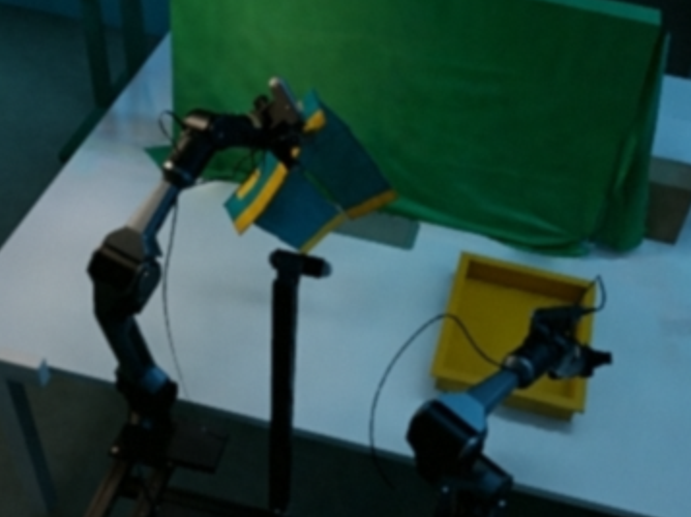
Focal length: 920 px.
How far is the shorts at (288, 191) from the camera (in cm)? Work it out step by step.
Real size ~ 29.5 cm
Endpoints: (236, 230), (359, 141)
Size in the image = sqrt((359 - 236)**2 + (230 - 141)**2) = 152 px
Distance from the camera = focal length * real size / size in the image = 920 * 29.5 / 152 = 178.6 cm
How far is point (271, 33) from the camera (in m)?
1.931
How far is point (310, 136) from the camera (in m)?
1.606
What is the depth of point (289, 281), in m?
1.244
